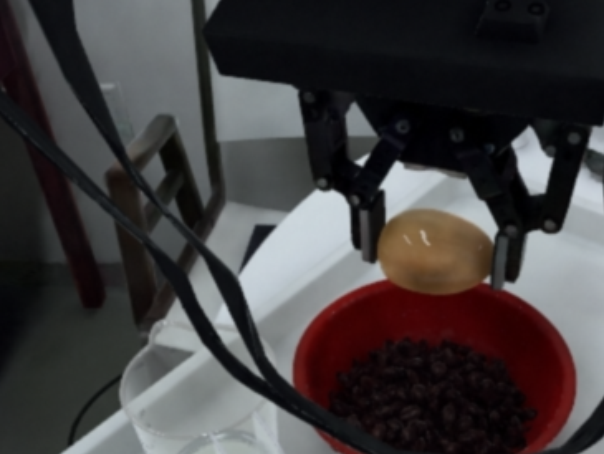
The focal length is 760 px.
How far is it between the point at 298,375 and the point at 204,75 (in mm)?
944

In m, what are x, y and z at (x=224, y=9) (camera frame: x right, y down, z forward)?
(-0.026, -0.074, 0.266)

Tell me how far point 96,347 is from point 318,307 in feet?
3.895

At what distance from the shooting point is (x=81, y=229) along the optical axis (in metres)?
1.659

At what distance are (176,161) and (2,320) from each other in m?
0.755

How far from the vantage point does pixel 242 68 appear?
10.64 inches

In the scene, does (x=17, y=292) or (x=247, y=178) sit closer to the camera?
(x=247, y=178)

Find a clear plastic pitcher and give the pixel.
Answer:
[229, 444]

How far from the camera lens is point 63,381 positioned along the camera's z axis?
1.570 m

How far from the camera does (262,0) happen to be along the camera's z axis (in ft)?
0.867

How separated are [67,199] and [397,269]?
131.1cm

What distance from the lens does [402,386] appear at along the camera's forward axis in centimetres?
47.0

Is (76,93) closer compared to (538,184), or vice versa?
(76,93)

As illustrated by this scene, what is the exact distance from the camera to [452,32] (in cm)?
23.6

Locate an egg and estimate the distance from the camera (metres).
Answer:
[454, 264], 0.385 metres

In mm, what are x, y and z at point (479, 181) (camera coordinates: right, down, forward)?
(82, -21, 349)

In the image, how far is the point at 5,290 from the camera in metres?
1.834

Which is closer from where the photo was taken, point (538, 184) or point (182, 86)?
point (538, 184)

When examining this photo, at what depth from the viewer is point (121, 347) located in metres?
1.639
